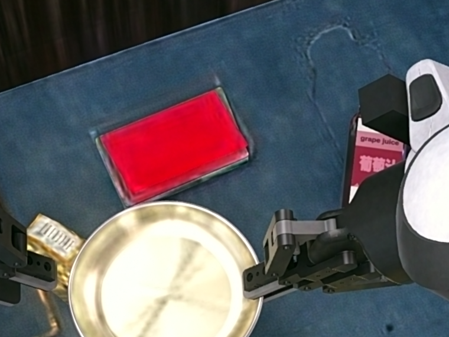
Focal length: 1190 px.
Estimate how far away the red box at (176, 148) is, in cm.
106.0
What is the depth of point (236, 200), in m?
1.050
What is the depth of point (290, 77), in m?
1.095
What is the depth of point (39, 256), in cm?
78.1
